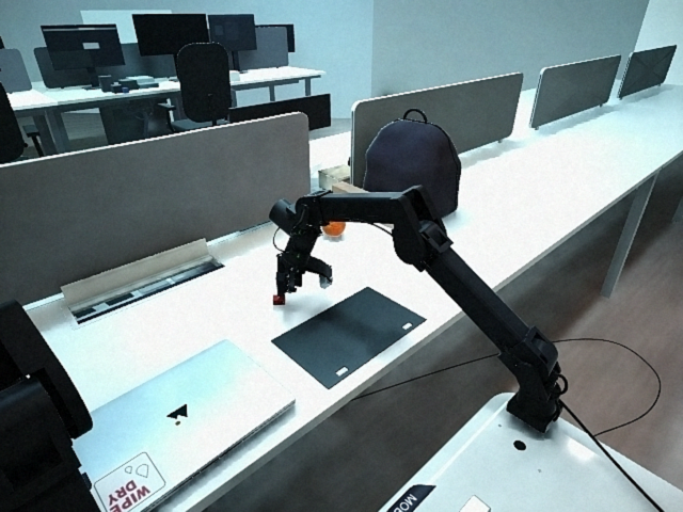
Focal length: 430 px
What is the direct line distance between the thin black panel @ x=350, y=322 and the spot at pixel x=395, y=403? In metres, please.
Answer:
0.88 metres
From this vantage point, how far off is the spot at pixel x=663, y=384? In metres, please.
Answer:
1.78 metres
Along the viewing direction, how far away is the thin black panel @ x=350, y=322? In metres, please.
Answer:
0.96 metres
